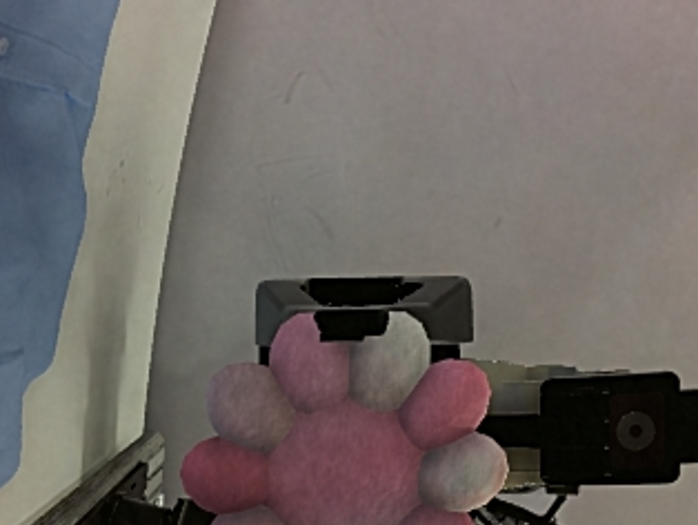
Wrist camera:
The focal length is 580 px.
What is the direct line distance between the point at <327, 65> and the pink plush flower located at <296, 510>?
658 millimetres.
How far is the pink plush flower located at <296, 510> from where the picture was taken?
104 millimetres.
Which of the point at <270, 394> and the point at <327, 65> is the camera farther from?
The point at <327, 65>.
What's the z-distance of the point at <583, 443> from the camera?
163 millimetres.
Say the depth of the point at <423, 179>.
694 millimetres.
